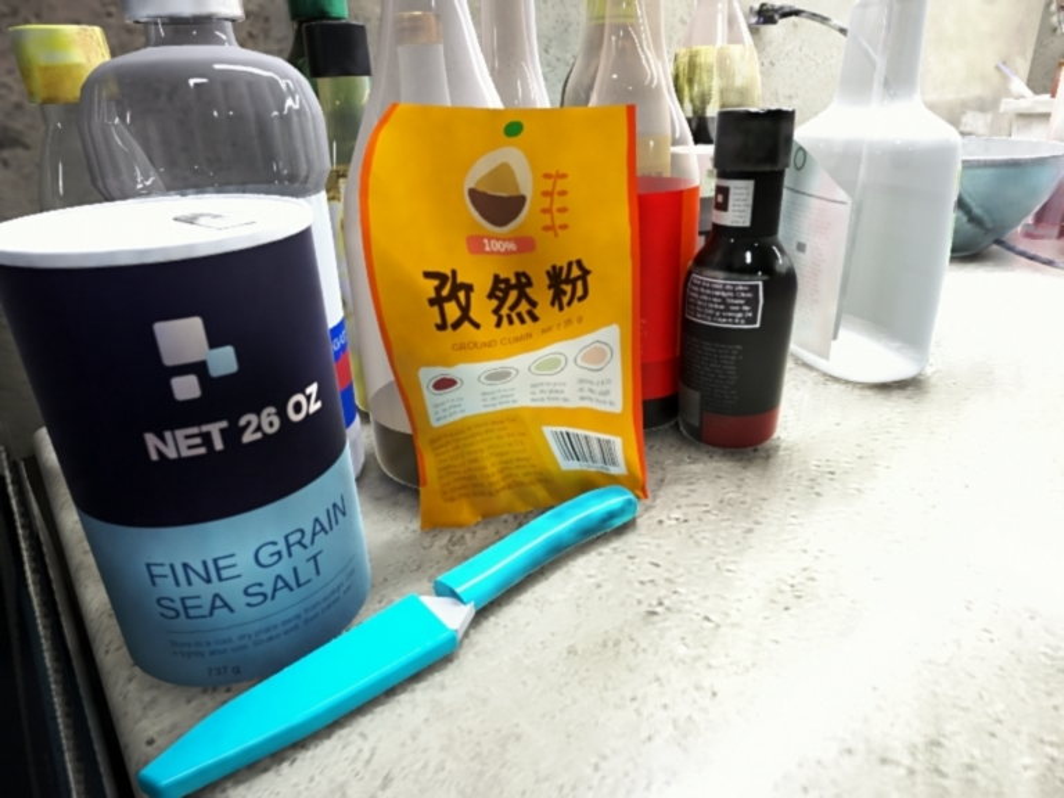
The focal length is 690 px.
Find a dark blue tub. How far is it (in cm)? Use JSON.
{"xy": [173, 363], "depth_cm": 17.6}
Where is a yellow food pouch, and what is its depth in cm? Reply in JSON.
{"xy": [482, 344], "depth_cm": 26.3}
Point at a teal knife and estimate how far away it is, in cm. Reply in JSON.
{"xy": [312, 707], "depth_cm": 19.7}
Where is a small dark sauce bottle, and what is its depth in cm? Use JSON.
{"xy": [743, 238], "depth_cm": 30.5}
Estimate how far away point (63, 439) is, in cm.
18.8
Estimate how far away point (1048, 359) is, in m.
0.43
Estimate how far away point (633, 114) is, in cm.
28.2
